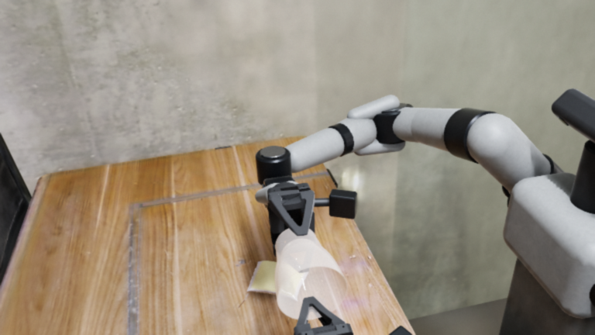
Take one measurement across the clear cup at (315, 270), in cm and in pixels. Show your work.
True size ≈ 8.5 cm
Edges: (274, 276), (339, 268)
Size in pixels = √((339 - 274)² + (276 - 268)²) = 65 px
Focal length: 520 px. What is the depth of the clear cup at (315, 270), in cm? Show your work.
Depth = focal length · true size / size in pixels = 520 · 8.5 / 65 = 68.0 cm
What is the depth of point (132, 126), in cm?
138.1
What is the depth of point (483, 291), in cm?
203.9
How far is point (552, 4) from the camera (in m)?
1.490
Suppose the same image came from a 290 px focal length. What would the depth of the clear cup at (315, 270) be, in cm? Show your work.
Depth = focal length · true size / size in pixels = 290 · 8.5 / 65 = 37.9 cm
